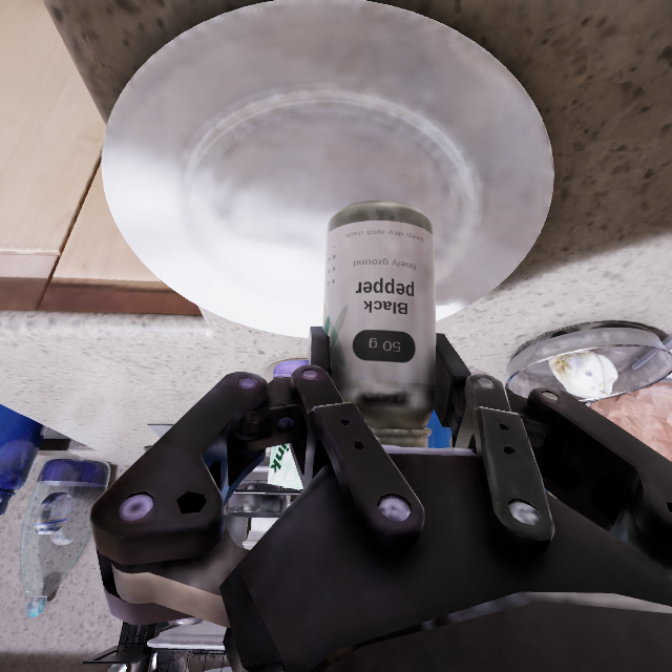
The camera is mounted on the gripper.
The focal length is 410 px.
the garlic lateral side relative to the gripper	right
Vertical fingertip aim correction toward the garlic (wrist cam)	down
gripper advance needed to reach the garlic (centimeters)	13.0
